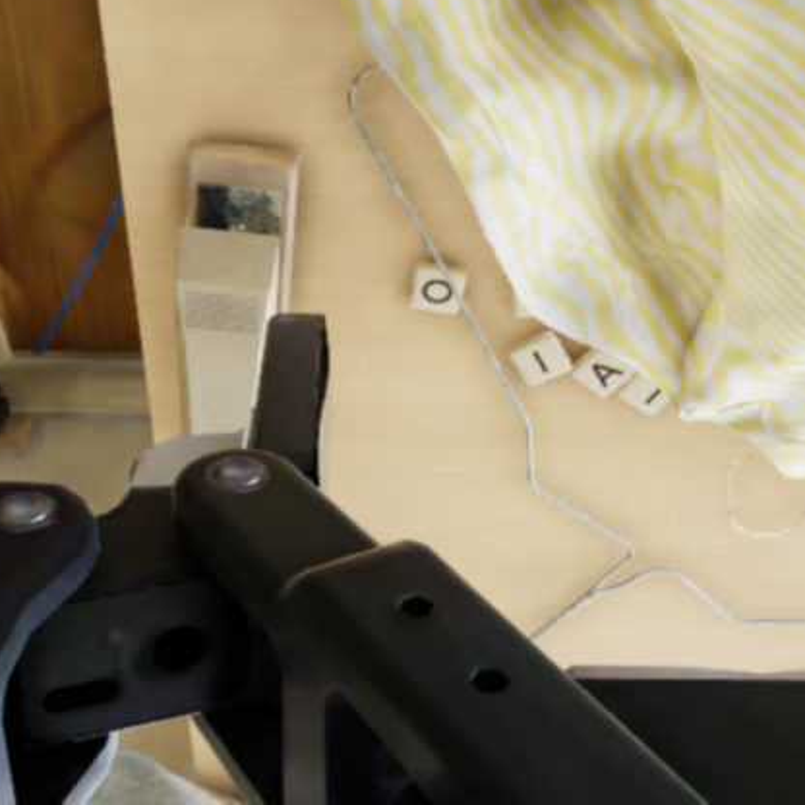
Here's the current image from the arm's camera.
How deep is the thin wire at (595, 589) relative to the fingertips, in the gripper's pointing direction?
32.7 centimeters along the approach axis.
